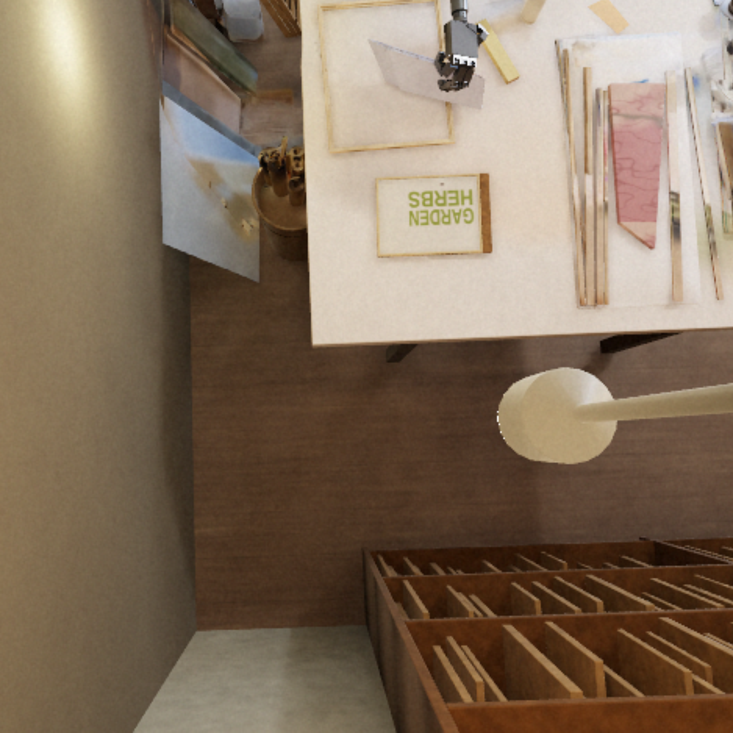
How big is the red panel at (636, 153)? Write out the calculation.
Actual size: about 51.6 cm
Opposite edges: (636, 82), (636, 238)
Size in the image = 238 - 82 = 156 px
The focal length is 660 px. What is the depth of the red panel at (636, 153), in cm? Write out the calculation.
Depth = focal length * actual size / size in the image = 660 * 51.6 / 156 = 218.3 cm
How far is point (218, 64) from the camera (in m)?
2.898
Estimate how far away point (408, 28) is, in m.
2.215
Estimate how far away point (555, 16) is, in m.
2.210
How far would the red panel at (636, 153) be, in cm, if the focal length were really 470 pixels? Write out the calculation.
Depth = focal length * actual size / size in the image = 470 * 51.6 / 156 = 155.5 cm
